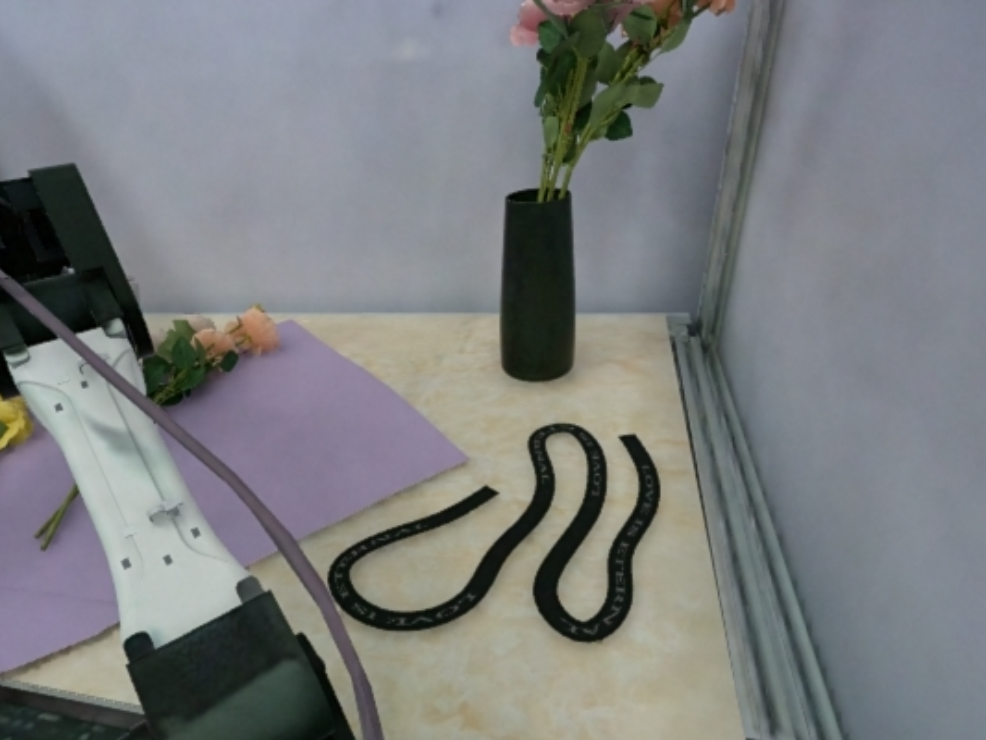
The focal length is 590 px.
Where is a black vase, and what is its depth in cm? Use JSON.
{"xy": [537, 226], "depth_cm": 63.3}
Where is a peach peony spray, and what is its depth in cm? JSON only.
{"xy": [254, 330], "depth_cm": 86.2}
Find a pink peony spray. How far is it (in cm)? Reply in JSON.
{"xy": [581, 82], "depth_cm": 52.8}
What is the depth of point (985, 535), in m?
0.272
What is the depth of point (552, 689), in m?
0.393
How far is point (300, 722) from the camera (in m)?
0.254
